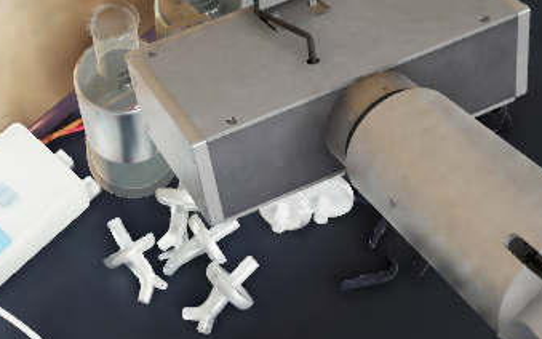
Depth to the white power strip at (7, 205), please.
51.2 centimetres
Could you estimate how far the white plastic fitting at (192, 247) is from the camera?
52.1 centimetres
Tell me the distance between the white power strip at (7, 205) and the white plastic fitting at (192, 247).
11.9 centimetres
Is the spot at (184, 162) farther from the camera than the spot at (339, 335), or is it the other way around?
the spot at (339, 335)
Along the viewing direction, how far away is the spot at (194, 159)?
31.8 centimetres
